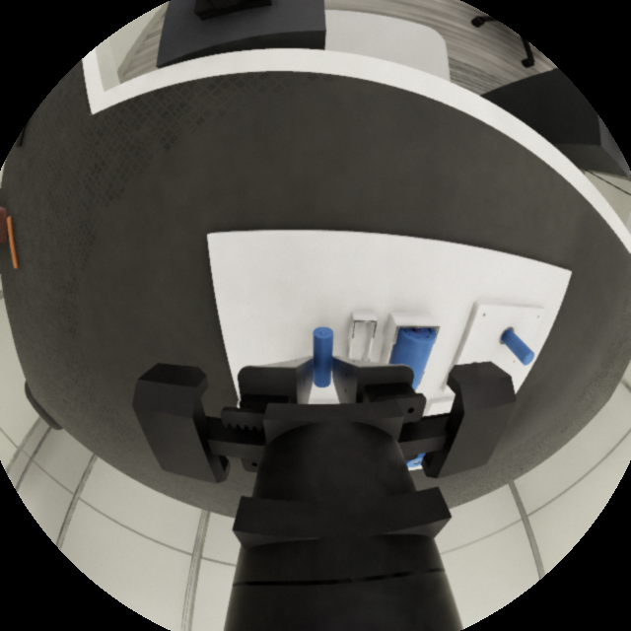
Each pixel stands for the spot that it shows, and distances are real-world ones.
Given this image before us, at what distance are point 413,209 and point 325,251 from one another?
2.90 inches

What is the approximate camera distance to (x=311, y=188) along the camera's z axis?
5.88 inches

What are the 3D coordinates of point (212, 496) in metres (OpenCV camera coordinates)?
(-0.272, 0.477, 0.463)

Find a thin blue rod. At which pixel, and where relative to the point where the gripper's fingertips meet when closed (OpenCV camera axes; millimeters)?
(325, 341), offset (1, -17, -18)

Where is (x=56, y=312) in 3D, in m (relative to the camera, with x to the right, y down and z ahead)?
(-0.367, -0.005, 0.195)

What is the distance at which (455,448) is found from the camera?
0.084m

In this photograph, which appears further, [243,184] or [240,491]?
[240,491]

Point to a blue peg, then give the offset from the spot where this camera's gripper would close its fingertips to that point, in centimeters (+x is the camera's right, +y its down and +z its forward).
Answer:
[523,354], offset (18.5, 0.1, -2.2)

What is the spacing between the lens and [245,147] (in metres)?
0.133

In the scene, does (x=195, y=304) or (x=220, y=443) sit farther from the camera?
(x=195, y=304)

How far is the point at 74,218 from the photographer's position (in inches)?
5.58

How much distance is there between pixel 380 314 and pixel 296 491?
159mm

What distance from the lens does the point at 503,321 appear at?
18.4cm

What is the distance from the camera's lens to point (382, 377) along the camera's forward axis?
109mm

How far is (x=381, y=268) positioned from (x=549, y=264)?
201 mm

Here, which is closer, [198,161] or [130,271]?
[198,161]

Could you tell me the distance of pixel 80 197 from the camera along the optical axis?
0.436 feet

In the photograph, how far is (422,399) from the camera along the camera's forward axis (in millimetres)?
91

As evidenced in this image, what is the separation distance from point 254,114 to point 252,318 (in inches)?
6.25
